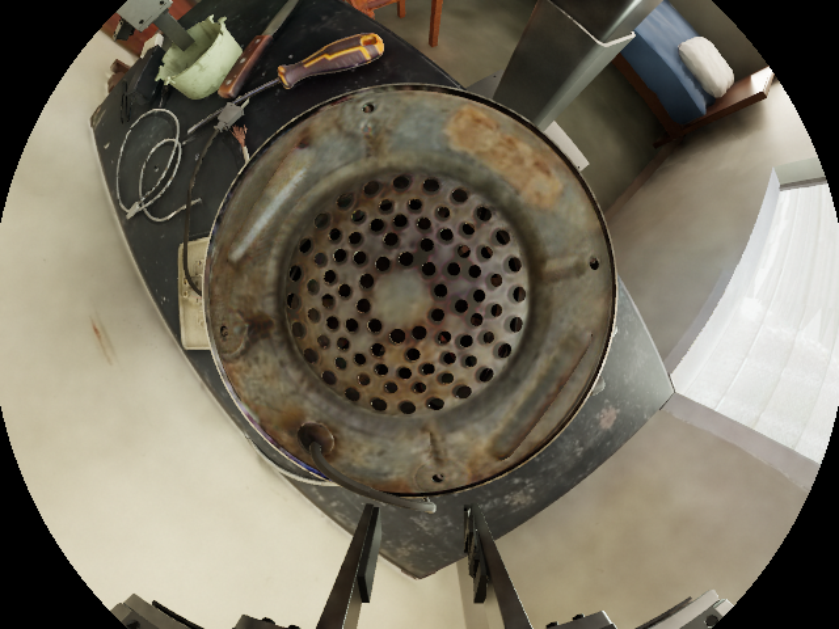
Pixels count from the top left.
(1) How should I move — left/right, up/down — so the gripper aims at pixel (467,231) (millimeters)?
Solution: 20 millimeters right, 138 millimeters up
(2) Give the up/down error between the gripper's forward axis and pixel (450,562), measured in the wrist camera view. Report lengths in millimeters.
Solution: 228 millimeters down
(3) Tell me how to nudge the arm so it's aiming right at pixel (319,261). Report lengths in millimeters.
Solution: 73 millimeters left, 140 millimeters up
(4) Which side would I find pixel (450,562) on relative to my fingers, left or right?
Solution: right
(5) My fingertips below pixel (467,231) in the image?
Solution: yes
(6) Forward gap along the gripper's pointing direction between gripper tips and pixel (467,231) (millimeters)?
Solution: 6 millimeters
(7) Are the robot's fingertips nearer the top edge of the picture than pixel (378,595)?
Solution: yes
